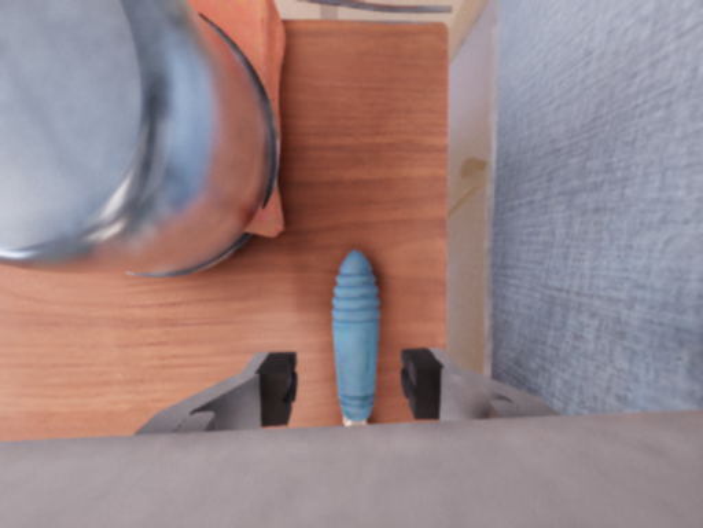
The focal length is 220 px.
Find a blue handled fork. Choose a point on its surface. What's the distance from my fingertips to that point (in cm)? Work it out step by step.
Where the fingertips would meet: pixel (349, 366), depth ~ 9.0 cm
Blue handled fork: pixel (357, 314), depth ~ 10.0 cm
Forward = object depth - fingertip depth = 10.0 - 9.0 = 1.0 cm
Right of the fingertips ~ 0.4 cm
Down from the fingertips ~ -1.9 cm
Total distance = sqrt(forward**2 + right**2 + down**2) = sqrt(1.0**2 + 0.4**2 + (-1.9)**2) = 2.2 cm
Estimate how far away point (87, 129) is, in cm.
5.5
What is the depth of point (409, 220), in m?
0.12
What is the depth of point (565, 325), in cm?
13.8
